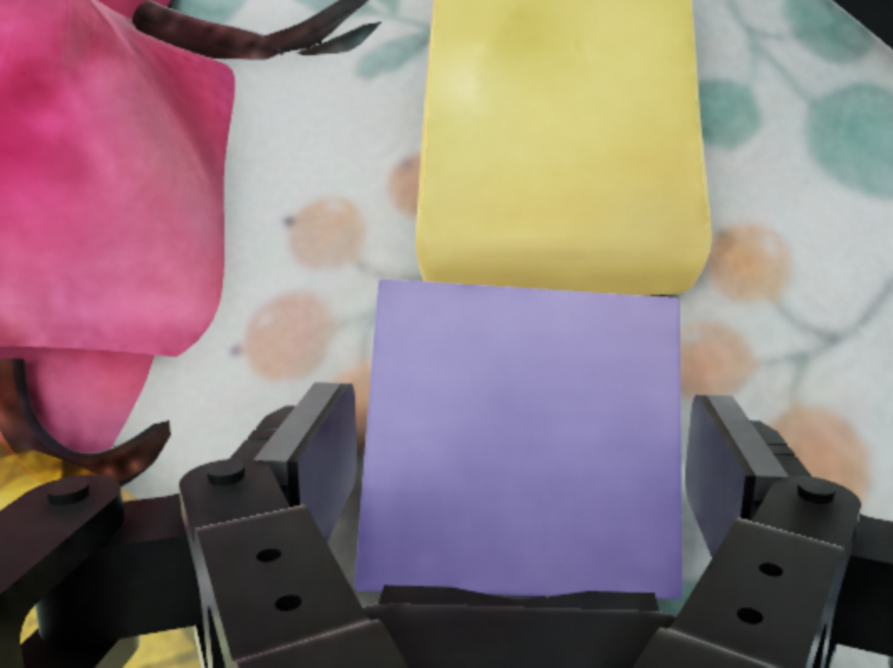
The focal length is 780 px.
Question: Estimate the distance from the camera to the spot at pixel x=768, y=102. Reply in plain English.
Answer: It's about 20.6 cm away.

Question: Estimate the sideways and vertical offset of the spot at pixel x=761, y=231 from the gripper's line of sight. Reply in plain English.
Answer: Correction is 5.9 cm right and 3.2 cm up.

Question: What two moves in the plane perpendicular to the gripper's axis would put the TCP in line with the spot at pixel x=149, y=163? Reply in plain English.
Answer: Go 8.1 cm left and 5.1 cm up.

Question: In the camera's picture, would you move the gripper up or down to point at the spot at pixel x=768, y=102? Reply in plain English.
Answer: Direction: up.

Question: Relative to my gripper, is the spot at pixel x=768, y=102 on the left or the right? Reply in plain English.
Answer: Pretty sure it's right.

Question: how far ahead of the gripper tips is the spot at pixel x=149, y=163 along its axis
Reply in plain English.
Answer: Estimated 3.0 cm.

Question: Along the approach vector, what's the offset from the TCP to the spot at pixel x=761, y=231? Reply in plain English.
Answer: 5.2 cm forward.

